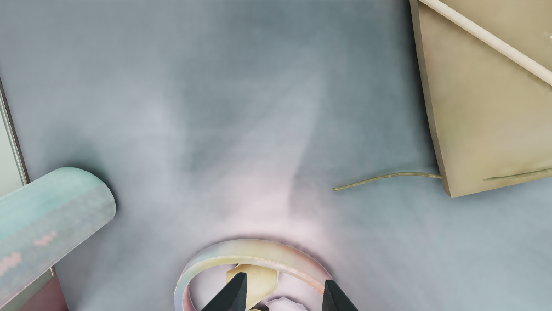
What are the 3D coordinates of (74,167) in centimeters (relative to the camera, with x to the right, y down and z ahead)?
(-9.3, 0.6, 12.5)

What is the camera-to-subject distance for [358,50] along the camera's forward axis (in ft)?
0.329

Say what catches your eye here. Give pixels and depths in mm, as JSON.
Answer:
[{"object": "bottle", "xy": [38, 217], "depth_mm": 95}, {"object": "round ring", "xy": [268, 258], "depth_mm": 123}, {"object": "long thin rod", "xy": [459, 21], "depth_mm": 83}]

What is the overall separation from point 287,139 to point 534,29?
8.8 centimetres

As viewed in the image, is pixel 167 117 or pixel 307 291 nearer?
pixel 167 117

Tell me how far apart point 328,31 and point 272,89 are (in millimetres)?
29

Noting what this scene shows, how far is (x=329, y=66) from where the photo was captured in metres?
0.103

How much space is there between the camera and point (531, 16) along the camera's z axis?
8.3 centimetres

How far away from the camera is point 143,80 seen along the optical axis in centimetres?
10.9

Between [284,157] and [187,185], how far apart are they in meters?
0.047

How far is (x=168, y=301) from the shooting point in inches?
6.10

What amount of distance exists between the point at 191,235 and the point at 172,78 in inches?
3.01

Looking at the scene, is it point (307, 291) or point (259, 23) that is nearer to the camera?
point (259, 23)

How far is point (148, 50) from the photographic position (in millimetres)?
104

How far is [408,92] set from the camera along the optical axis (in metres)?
0.105

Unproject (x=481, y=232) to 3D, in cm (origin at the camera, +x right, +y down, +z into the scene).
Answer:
(9.6, 3.6, 12.7)

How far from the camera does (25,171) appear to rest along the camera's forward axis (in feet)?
0.416

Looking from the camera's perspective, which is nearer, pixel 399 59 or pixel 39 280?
pixel 399 59
